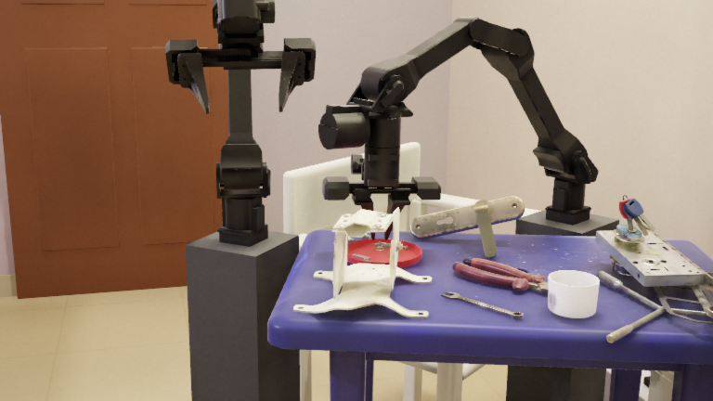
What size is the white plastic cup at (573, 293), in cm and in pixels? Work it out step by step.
True span ≈ 6.4 cm
Endpoints: (547, 292), (597, 295)
Span in pixels = √((597 - 547)² + (295 - 292)²) = 50 px
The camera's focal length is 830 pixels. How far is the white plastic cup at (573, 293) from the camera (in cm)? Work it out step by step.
Depth = focal length · true span / span in pixels = 830 · 6.4 / 50 = 106.2 cm
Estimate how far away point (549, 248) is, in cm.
139.9
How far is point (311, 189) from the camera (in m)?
1.787
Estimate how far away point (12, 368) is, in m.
2.554
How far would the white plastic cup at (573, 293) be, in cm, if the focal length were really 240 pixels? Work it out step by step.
Depth = focal length · true span / span in pixels = 240 · 6.4 / 50 = 30.7 cm
